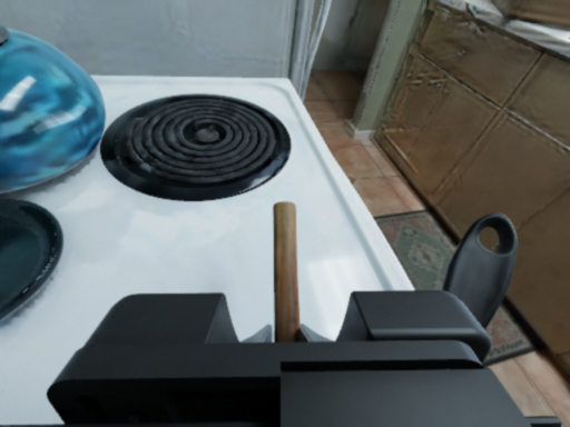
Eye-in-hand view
In the actual world, the cabinet door at (436, 145) is how far from the cabinet drawer at (485, 66)?
a: 41 cm
b: 20 cm
c: 60 cm
d: 28 cm
Answer: a
Could you tell me how long the cabinet door at (436, 145) is in the real world?
a: 52 cm
b: 26 cm
Answer: a
how far is it the wooden spoon at (282, 237) to the black pan at (480, 275)
a: 57 cm
b: 6 cm
c: 27 cm
d: 12 cm
Answer: d
Range to the wooden spoon at (282, 237)?
a: 8 cm
b: 16 cm
Answer: b
